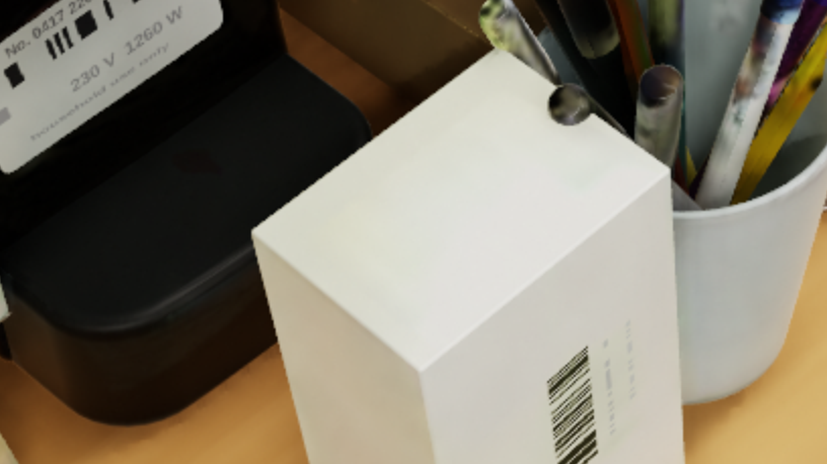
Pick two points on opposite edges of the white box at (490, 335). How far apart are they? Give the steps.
Real size ~ 8.9 cm
Endpoints: (290, 387), (674, 289)
Apparent size = sqrt((674 - 290)**2 + (387 - 289)**2) = 396 px
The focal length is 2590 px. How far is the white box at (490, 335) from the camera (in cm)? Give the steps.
Distance = focal length * real size / apparent size = 2590 * 8.9 / 396 = 58.2 cm
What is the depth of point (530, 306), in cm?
53.9
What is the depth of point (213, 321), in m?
0.651
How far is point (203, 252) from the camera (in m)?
0.647
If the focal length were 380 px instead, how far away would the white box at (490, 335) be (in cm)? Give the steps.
Distance = focal length * real size / apparent size = 380 * 8.9 / 396 = 8.5 cm
